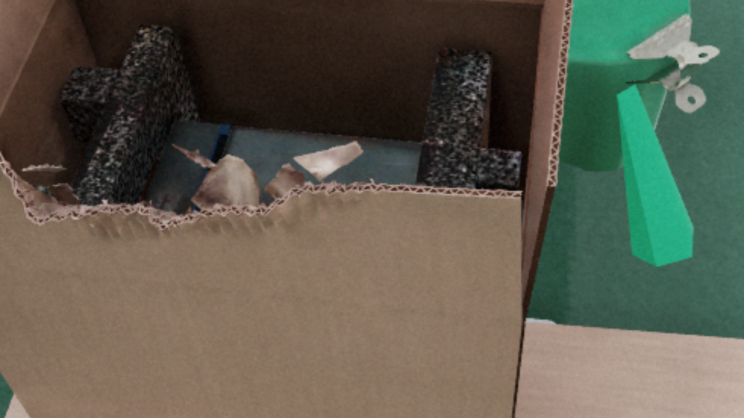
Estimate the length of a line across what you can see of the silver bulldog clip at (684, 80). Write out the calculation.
Real span: about 7.7 cm
Edges: (648, 38), (704, 103)
Apparent span = sqrt((704 - 648)^2 + (103 - 38)^2) = 86 px
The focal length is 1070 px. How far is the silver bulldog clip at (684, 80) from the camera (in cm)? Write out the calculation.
Distance from the camera = focal length * real span / apparent span = 1070 * 7.7 / 86 = 95.8 cm
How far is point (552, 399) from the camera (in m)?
1.312
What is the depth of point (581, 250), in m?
1.688
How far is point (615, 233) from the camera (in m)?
1.706
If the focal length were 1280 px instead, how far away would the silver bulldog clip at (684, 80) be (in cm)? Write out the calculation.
Distance from the camera = focal length * real span / apparent span = 1280 * 7.7 / 86 = 114.6 cm
